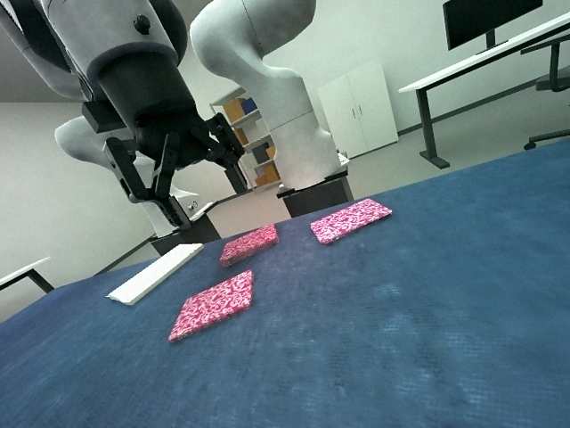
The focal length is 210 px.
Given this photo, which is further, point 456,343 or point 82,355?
point 82,355

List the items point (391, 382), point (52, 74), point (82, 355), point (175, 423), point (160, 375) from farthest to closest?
point (52, 74) > point (82, 355) > point (160, 375) > point (175, 423) > point (391, 382)

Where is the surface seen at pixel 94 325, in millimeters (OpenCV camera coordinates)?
(-282, 165, 306)

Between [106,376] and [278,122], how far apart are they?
0.443 metres

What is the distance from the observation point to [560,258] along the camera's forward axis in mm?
121

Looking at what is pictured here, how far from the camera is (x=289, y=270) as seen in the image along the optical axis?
22.2 cm

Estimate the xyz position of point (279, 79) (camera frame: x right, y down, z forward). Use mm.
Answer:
(-11, -256, 394)

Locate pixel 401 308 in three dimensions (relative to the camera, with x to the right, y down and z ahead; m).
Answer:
(0.076, 0.061, 0.135)

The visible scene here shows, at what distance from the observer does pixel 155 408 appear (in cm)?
14.5

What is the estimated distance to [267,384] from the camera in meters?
0.128

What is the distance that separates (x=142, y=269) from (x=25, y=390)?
9.20 inches

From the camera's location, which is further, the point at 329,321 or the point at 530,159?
the point at 530,159

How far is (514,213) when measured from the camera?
16.3 cm

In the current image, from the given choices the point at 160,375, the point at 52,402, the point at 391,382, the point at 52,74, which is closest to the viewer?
the point at 391,382

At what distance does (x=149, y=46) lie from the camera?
7.37 inches

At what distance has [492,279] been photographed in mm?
126

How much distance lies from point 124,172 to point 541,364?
0.954 ft

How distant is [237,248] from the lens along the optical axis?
1.009 feet

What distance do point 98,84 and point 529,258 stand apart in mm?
379

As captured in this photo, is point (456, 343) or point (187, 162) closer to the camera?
point (456, 343)

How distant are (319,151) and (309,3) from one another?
251 mm

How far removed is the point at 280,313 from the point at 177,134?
0.204 metres

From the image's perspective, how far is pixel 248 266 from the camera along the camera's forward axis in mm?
268
